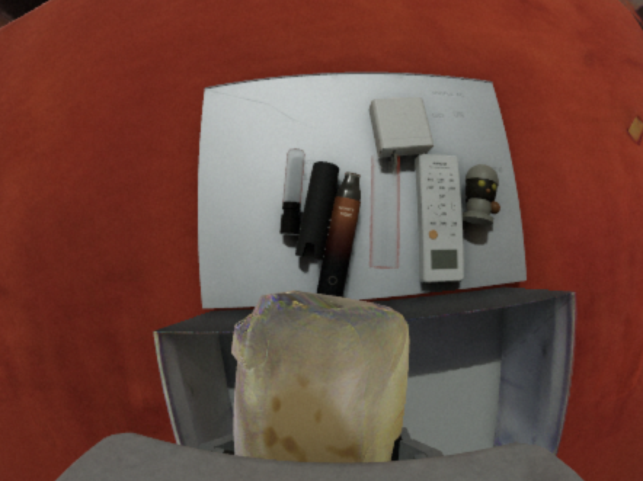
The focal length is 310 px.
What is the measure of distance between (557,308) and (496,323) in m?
0.11

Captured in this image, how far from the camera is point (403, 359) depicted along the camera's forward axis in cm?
14.1

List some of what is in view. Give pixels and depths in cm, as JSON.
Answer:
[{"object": "black cylindrical tube", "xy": [314, 228], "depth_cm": 27.7}, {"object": "orange black vape pen", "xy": [338, 228], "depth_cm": 28.3}, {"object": "white charger plug", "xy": [400, 132], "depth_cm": 28.1}, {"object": "small clear vial", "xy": [298, 154], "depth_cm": 29.1}, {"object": "clear flat strip", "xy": [381, 166], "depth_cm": 27.9}, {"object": "white remote control", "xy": [437, 214], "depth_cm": 28.4}]

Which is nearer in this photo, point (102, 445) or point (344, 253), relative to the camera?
point (102, 445)

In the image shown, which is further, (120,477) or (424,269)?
(424,269)

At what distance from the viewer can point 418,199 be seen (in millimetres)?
299

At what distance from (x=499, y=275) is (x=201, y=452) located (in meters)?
0.32

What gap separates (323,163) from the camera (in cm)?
28.1

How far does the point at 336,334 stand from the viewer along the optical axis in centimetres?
12.6

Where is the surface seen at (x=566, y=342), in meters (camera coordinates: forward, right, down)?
(0.202, 0.215, 0.089)

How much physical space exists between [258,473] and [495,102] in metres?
0.41

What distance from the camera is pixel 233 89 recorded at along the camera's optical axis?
0.31 meters

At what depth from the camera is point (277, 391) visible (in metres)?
0.12

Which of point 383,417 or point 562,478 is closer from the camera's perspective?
point 562,478

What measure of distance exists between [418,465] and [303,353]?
6.8 cm

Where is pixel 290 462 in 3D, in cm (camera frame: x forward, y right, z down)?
(10.3, -1.4, 9.0)

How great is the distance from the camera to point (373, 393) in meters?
0.12

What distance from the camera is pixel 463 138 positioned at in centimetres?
30.8
